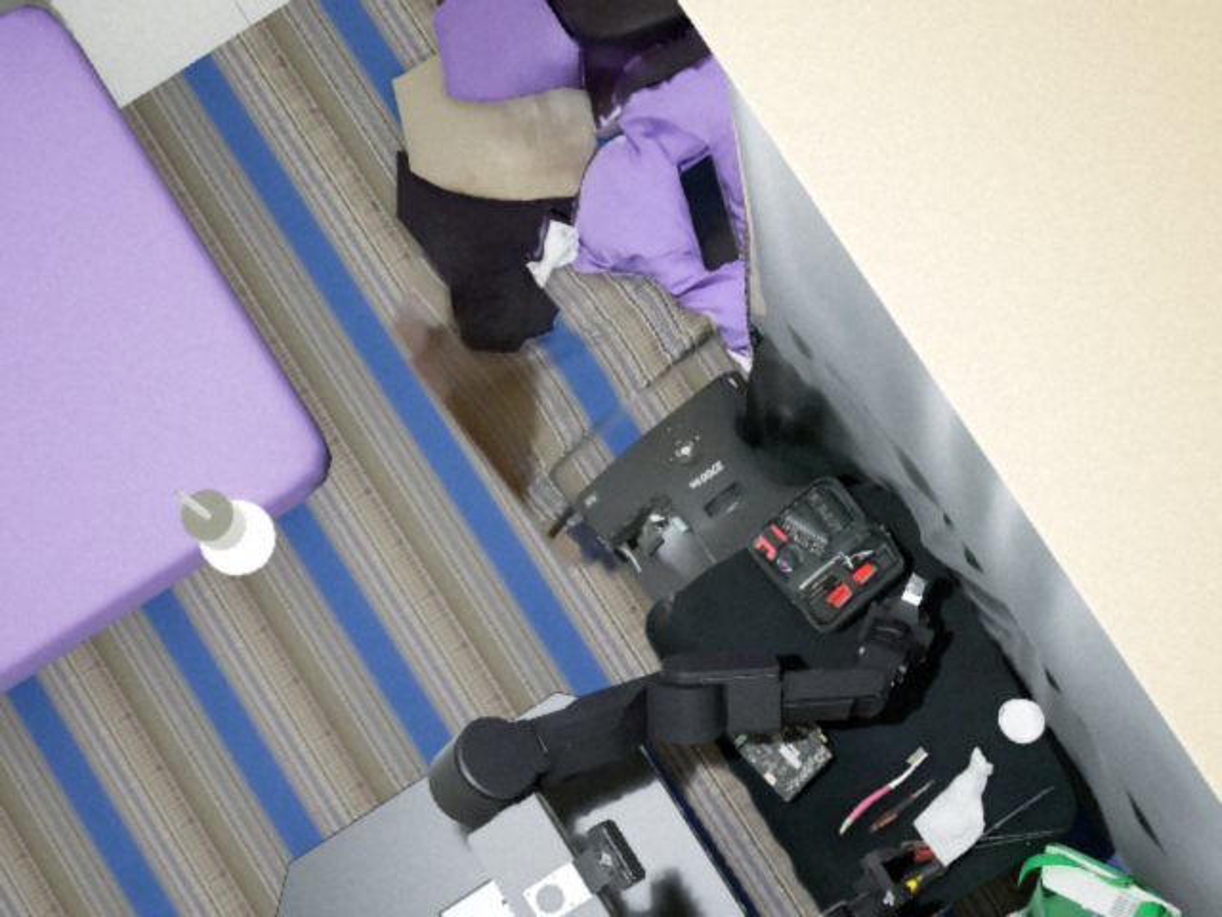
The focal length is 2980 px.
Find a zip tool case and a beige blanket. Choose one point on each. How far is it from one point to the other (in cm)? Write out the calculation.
Zip tool case: pixel (877, 549), depth ≈ 447.6 cm
Beige blanket: pixel (522, 155), depth ≈ 486.4 cm
Offset across the image ≈ 83.3 cm
Depth offset = 486.4 - 447.6 = 38.8 cm
Straight-line distance = sqrt(offset across the image^2 + depth offset^2) = sqrt(83.3^2 + 38.8^2) = 91.9 cm
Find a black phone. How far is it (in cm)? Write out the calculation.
Pixel: (720, 243)
Edges: (695, 163), (725, 265)
Size in the image = sqrt((725 - 695)^2 + (265 - 163)^2) = 106 px
Actual size ≈ 17.1 cm
Depth = focal length * actual size / size in the image = 2980 * 17.1 / 106 = 480.7 cm
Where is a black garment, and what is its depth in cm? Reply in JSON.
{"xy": [480, 228], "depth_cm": 490.2}
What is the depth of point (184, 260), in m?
4.785
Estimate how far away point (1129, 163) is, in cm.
301.8
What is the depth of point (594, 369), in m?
4.861
